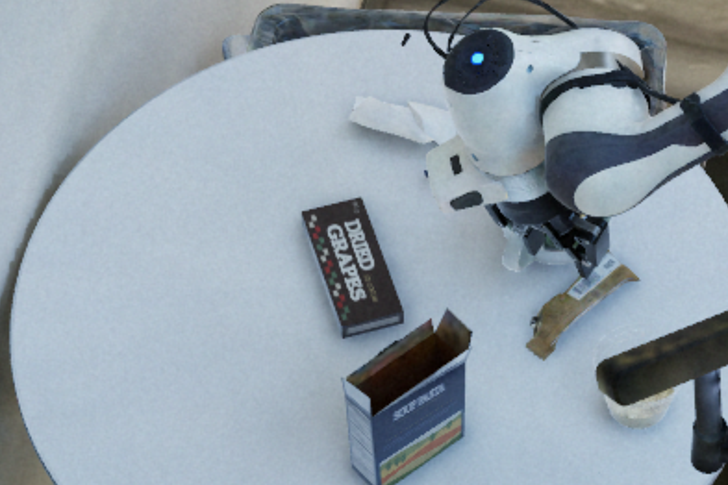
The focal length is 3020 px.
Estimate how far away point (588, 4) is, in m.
4.751
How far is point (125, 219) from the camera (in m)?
3.146
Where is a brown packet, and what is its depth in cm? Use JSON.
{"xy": [545, 343], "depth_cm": 302.5}
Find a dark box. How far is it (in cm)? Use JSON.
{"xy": [354, 282], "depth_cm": 306.3}
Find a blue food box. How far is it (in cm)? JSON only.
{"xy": [399, 385], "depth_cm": 290.5}
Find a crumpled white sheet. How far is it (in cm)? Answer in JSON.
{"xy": [428, 126], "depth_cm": 320.2}
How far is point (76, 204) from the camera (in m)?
3.160
